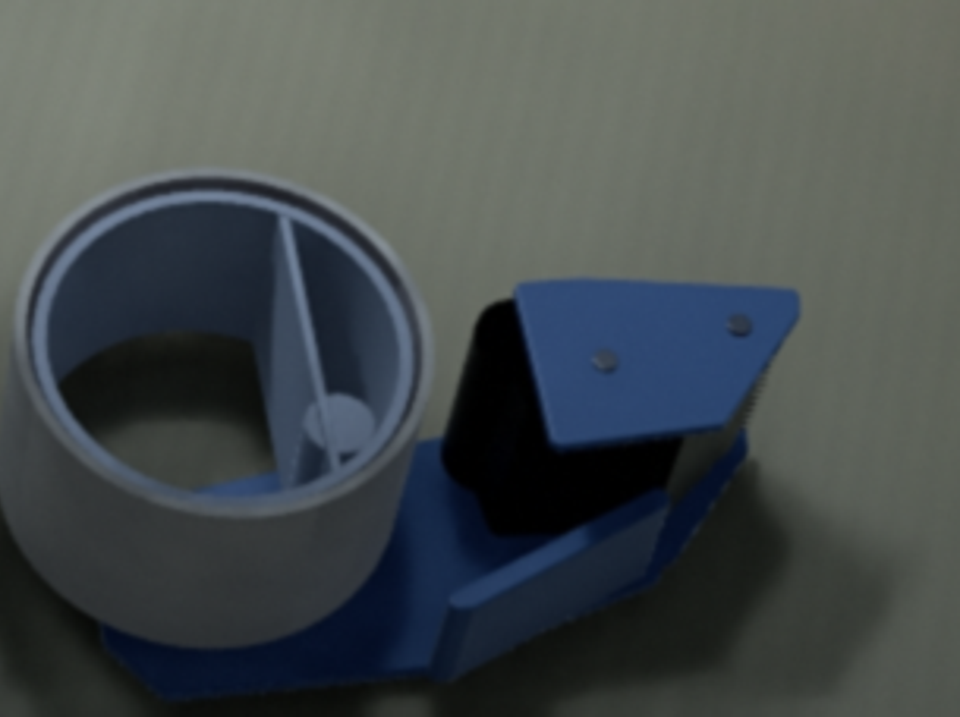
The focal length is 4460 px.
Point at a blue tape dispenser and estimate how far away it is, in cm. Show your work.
Location: (653, 419)
Edges: (266, 691), (769, 286)
Size in the image = √((769 − 266)² + (691 − 286)²) = 646 px
Physical size ≈ 12.5 cm
Depth = focal length × physical size ÷ size in the image = 4460 × 12.5 ÷ 646 = 86.3 cm
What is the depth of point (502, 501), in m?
0.873
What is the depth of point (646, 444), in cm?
86.0
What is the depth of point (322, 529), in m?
0.836
